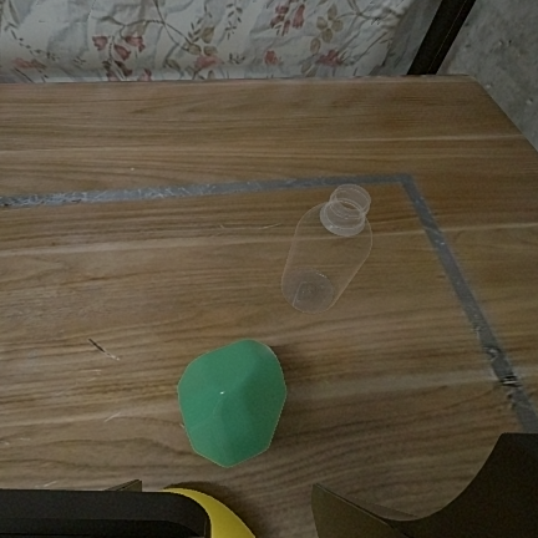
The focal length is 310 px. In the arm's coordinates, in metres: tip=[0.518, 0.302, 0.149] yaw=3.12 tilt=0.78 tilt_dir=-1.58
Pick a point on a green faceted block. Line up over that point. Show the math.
Green faceted block: pixel (219, 381)
Spot straight below the gripper: (229, 471)
Offset right in the picture ~ -0.008 m
Offset up in the picture ~ 0.052 m
Picture right, in the arm's axes = (cos(yaw), sin(yaw)) = (cos(3.12), sin(3.12)) = (-1.000, 0.022)
Picture up, in the arm's axes = (-sin(yaw), cos(yaw)) = (-0.022, -1.000)
Move = offset right * picture right + offset up * picture up = -0.008 * (-1.000, 0.022) + 0.052 * (-0.022, -1.000) = (0.007, -0.052) m
New position = tip + move = (0.518, 0.302) + (0.007, -0.052) = (0.525, 0.250) m
Distance to move = sqrt(0.007**2 + (-0.052)**2) = 0.052 m
Lined up already (within 0.02 m)? 0.052 >= 0.02, so no
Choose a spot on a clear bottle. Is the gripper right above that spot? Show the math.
Clear bottle: pixel (306, 279)
Spot straight below the gripper: (229, 471)
Offset right in the picture ~ 0.058 m
Offset up in the picture ~ 0.138 m
Picture right, in the arm's axes = (cos(yaw), sin(yaw)) = (cos(3.12), sin(3.12)) = (-1.000, 0.022)
Picture up, in the arm's axes = (-sin(yaw), cos(yaw)) = (-0.022, -1.000)
Move = offset right * picture right + offset up * picture up = 0.058 * (-1.000, 0.022) + 0.138 * (-0.022, -1.000) = (-0.061, -0.137) m
New position = tip + move = (0.518, 0.302) + (-0.061, -0.137) = (0.457, 0.165) m
Distance to move = sqrt((-0.061)**2 + (-0.137)**2) = 0.150 m
Lined up (within 0.02 m)? 0.150 >= 0.02, so no
